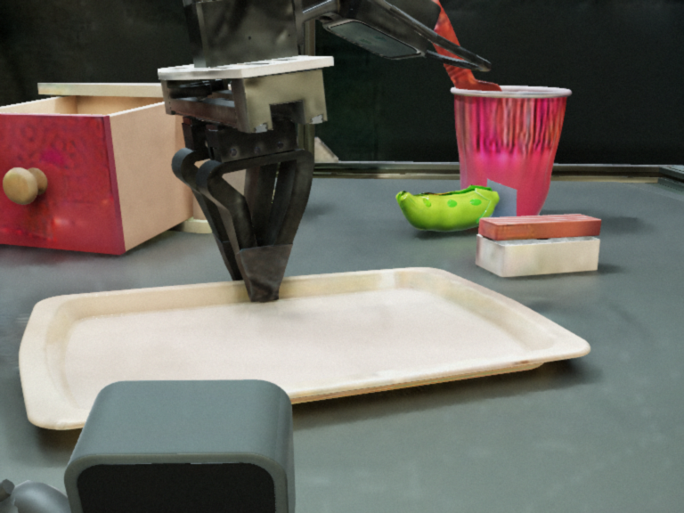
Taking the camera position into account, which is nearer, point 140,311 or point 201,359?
point 201,359

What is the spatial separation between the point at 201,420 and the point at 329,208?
0.54 meters

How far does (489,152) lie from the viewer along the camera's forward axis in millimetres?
599

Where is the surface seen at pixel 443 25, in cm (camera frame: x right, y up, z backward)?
(8.4, 19.0, -61.7)

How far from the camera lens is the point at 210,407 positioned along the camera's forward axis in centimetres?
16.3

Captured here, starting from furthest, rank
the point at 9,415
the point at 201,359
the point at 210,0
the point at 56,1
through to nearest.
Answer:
1. the point at 56,1
2. the point at 210,0
3. the point at 201,359
4. the point at 9,415

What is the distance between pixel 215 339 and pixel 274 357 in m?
0.04

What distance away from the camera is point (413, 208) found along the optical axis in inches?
22.07

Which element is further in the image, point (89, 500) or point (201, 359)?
point (201, 359)

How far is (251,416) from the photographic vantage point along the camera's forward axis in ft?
0.53

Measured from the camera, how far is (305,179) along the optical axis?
359 mm

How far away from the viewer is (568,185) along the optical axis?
2.829 ft

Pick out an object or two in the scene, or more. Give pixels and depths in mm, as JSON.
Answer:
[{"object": "green toy", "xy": [459, 207], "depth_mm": 576}]

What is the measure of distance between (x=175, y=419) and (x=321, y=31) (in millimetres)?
782

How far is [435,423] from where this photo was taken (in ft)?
0.86

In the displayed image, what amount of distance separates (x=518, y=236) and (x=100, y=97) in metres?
0.35

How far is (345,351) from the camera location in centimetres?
32.3

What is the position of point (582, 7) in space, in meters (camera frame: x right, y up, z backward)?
(0.283, 0.292, -0.880)
